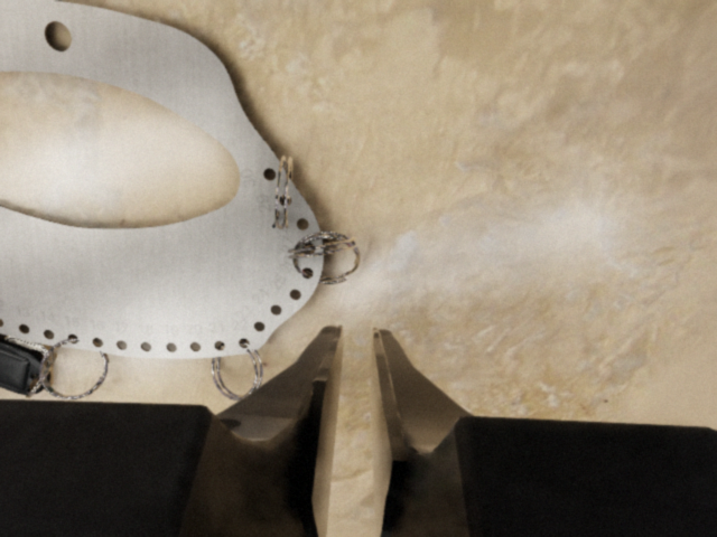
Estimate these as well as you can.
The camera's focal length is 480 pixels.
For this image, is the camera closer to pixel 564,365 or not, when compared with pixel 431,138? -> No.
For this image, determine the depth of pixel 435,327. (Unit: mm) -> It's 181 millimeters away.
What's the range from the camera to the metal key holder plate at 214,272 (mm)? -> Around 170 millimeters.
is pixel 266,423 closer than 39 millimeters to the camera -> No.
Using depth, how far is the metal key holder plate at 214,272 from pixel 564,365 (mm)? -> Around 137 millimeters, point to point.
